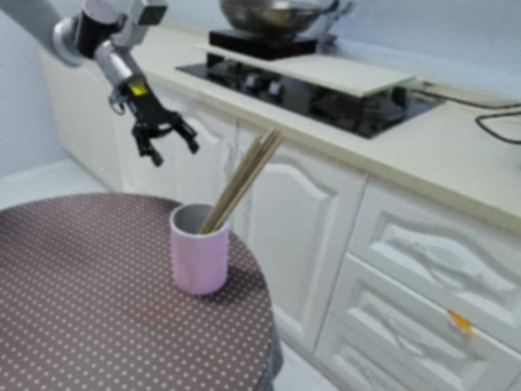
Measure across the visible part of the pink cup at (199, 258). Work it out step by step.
Actual span ≈ 13.6 cm
Edge pixels: (199, 202), (199, 294)
Apparent span = 294 - 202 = 92 px
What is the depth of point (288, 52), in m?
1.116
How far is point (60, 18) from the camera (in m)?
0.799
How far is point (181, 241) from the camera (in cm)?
47.9
